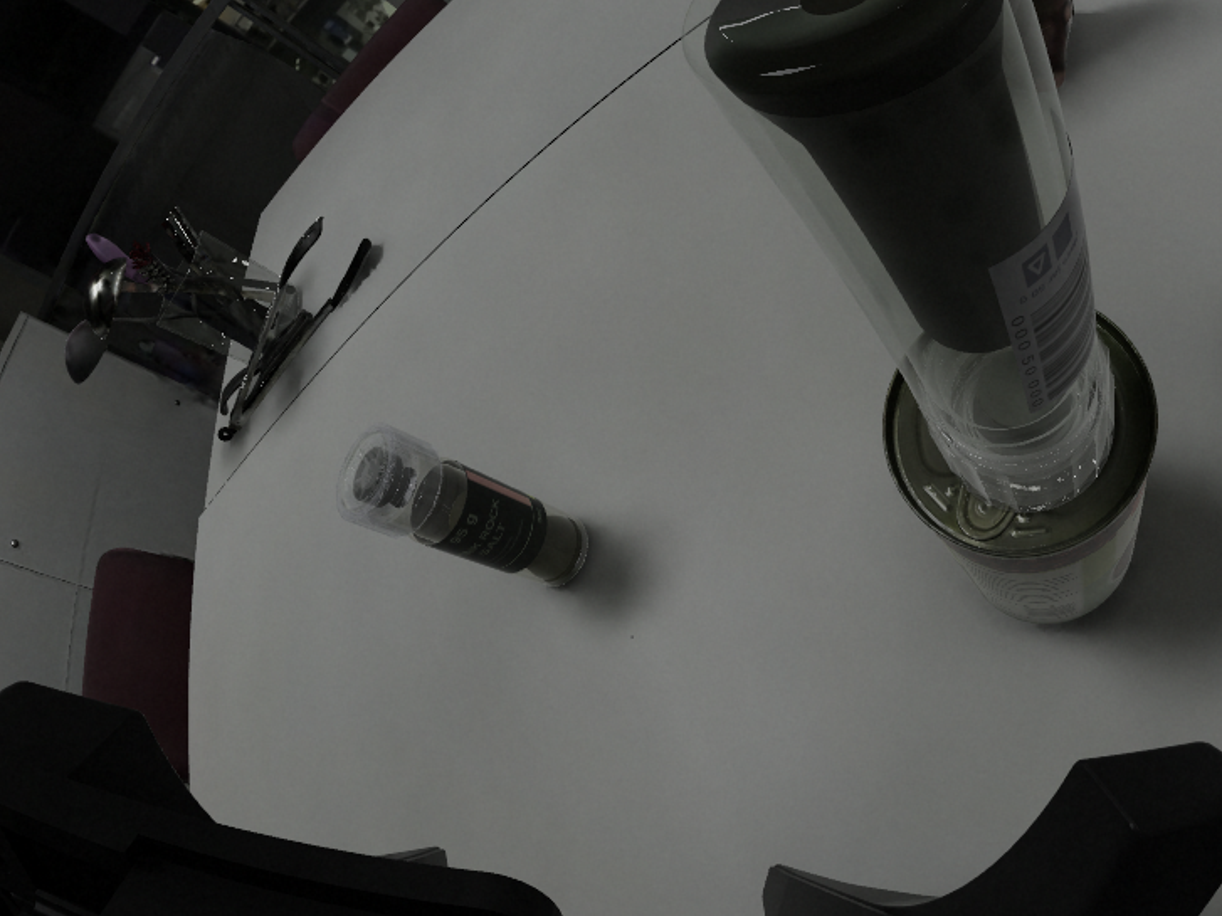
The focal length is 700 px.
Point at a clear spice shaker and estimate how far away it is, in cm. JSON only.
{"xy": [447, 500], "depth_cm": 30.8}
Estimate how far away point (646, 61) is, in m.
0.515
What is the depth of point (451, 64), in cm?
82.3
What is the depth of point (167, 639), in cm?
117.5
